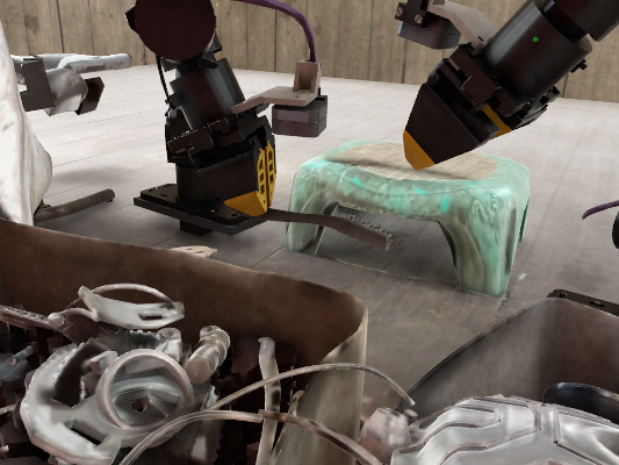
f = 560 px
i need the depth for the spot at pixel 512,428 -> Approx. 0.244 m
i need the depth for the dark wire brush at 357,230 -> Approx. 0.521 m
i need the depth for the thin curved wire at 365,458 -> Approx. 0.224 m
